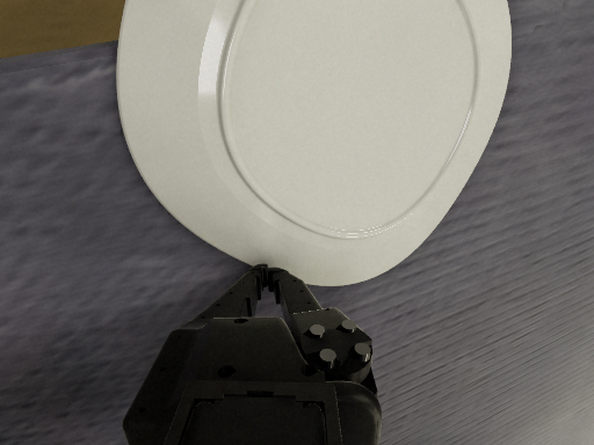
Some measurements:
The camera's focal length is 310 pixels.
required lateral move for point (442, 259): Right
point (408, 255) fingertip range: 8.7 centimetres
measured fingertip distance to point (462, 181): 11.8 centimetres
point (442, 259) forward distance from tips along the approach axis: 4.6 centimetres
